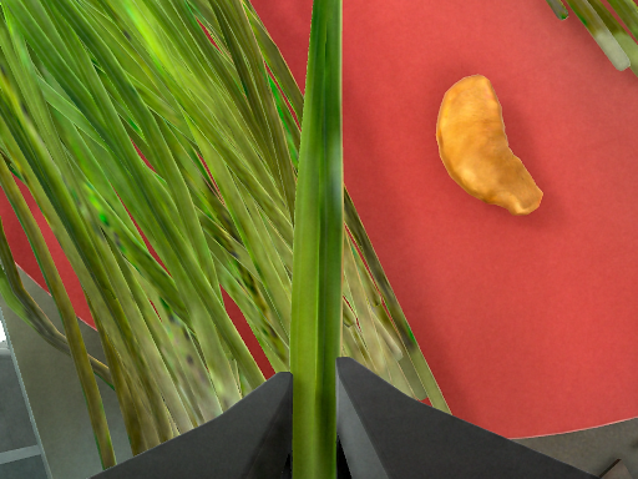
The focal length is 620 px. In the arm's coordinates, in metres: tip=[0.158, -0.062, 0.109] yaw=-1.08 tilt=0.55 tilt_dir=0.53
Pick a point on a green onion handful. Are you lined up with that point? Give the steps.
Green onion handful: at (112, 95)
Spot straight below the gripper: (320, 391)
Offset right in the image ≈ -0.066 m
Offset up in the image ≈ 0.089 m
Image right, in the arm's axes = (cos(yaw), sin(yaw)) = (cos(-1.08), sin(-1.08)) = (0.471, -0.882)
Image up, in the arm's axes = (-sin(yaw), cos(yaw)) = (0.882, 0.471)
Move = offset right × image right + offset up × image up = -0.066 × (0.471, -0.882) + 0.089 × (0.882, 0.471) = (0.047, 0.100) m
Goal = tip + move = (0.158, -0.062) + (0.047, 0.100) = (0.205, 0.038) m
Distance to move = √(0.047² + 0.100²) = 0.110 m
Lined up (within 0.02 m)? 0.110 ≥ 0.02, so no
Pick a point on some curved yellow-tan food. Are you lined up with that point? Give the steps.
Curved yellow-tan food: at (482, 155)
Spot straight below the gripper: (320, 391)
Offset right in the image ≈ 0.049 m
Offset up in the image ≈ 0.069 m
Image right, in the arm's axes = (cos(yaw), sin(yaw)) = (cos(-1.08), sin(-1.08)) = (0.471, -0.882)
Image up, in the arm's axes = (-sin(yaw), cos(yaw)) = (0.882, 0.471)
Move = offset right × image right + offset up × image up = 0.049 × (0.471, -0.882) + 0.069 × (0.882, 0.471) = (0.084, -0.011) m
Goal = tip + move = (0.158, -0.062) + (0.084, -0.011) = (0.242, -0.073) m
Distance to move = √(0.084² + (-0.011)²) = 0.085 m
Lined up (within 0.02 m)? 0.085 ≥ 0.02, so no
